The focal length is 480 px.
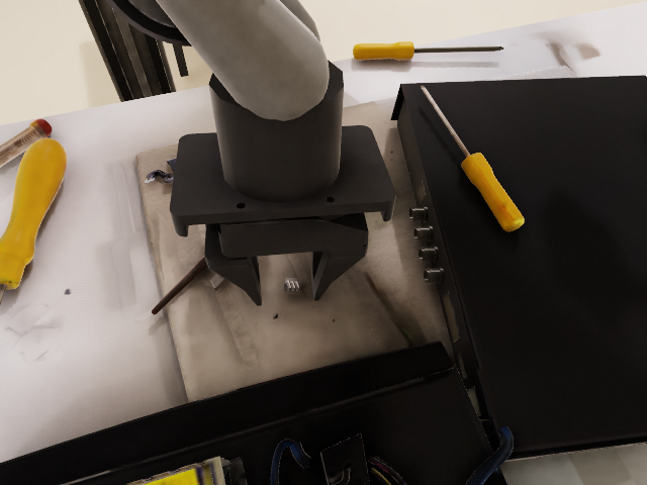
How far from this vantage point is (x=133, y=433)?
236 mm

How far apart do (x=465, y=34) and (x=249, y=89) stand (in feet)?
5.511

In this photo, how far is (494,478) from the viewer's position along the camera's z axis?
234 millimetres

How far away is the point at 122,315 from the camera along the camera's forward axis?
309mm

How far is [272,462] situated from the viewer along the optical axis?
0.227 metres

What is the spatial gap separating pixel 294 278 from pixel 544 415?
164 millimetres

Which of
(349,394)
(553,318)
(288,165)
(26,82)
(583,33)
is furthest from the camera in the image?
(26,82)

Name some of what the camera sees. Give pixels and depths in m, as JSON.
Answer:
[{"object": "large yellow screwdriver", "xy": [37, 187], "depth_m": 0.327}, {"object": "yellow handled screwdriver", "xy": [365, 51], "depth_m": 0.432}, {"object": "coloured wires", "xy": [351, 466], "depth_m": 0.225}, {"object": "brown paint brush", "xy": [178, 288], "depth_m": 0.308}, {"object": "small yellow screwdriver", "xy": [489, 192], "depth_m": 0.299}]

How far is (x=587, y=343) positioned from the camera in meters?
0.267

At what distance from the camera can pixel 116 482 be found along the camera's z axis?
223 millimetres

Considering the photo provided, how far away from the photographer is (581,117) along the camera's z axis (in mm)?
351

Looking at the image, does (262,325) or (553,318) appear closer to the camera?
(553,318)

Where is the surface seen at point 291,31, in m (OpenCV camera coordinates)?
(-0.011, -0.072, 0.162)

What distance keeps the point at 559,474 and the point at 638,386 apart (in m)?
0.069

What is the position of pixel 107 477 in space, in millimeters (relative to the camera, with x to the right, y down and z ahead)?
(-102, 111, 224)

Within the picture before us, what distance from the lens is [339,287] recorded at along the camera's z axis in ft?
1.050

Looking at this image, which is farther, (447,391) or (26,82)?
(26,82)

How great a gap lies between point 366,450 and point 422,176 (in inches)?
7.42
